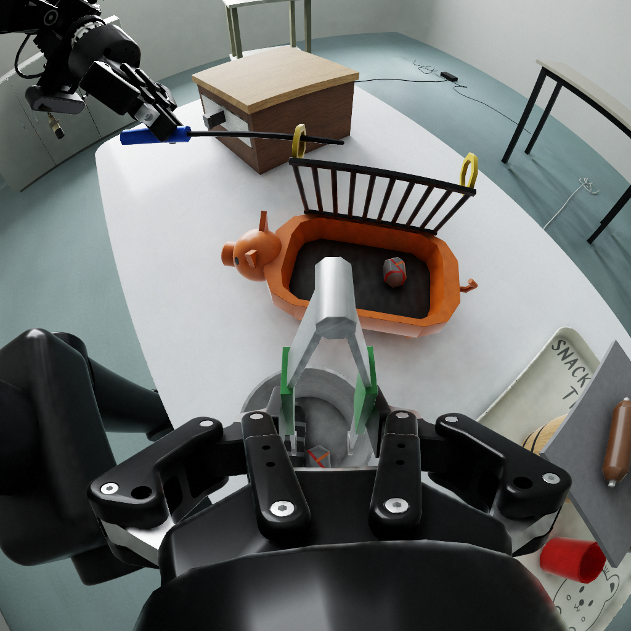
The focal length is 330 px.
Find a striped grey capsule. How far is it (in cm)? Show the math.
Pixel: (395, 273)
Endpoints: (392, 258), (396, 286)
Size in pixels = √((396 − 392)² + (286 − 258)²) = 28 px
Real size ≈ 3.0 cm
Depth = focal length × real size ÷ size in pixels = 330 × 3.0 ÷ 28 = 35.4 cm
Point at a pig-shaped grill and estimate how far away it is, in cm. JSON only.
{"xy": [294, 284], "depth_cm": 34.8}
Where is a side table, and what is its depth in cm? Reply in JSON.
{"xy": [618, 115], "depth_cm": 84.6}
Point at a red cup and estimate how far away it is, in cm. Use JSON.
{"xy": [560, 557], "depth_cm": 19.8}
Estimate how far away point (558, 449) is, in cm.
17.0
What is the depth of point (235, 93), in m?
0.377
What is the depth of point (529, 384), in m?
0.321
